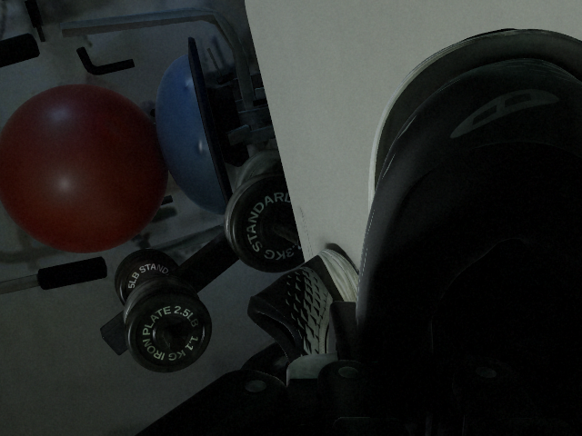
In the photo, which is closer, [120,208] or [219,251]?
[219,251]

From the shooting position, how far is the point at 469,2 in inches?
12.97

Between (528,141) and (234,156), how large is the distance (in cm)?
193.5

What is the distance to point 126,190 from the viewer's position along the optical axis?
1931 mm

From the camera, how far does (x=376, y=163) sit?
0.19m

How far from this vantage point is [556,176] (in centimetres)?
9.9

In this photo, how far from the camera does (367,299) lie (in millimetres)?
131

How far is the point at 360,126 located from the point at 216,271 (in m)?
0.60

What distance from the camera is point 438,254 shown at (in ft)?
0.36

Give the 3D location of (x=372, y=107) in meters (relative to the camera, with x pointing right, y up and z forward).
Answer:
(0.062, 0.084, 0.466)

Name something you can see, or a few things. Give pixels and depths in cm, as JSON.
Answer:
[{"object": "exercise ball", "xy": [72, 158], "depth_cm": 184.0}, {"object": "round black weight", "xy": [182, 333], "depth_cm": 92.1}]

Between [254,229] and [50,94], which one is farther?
[50,94]

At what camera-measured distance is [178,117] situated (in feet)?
6.16

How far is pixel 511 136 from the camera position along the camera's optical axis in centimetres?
10.5

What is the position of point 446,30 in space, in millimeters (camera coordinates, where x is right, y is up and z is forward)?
(90, 109, 355)

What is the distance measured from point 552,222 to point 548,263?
0.060ft

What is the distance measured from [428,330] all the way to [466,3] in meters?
0.26

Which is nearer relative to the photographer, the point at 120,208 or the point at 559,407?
the point at 559,407
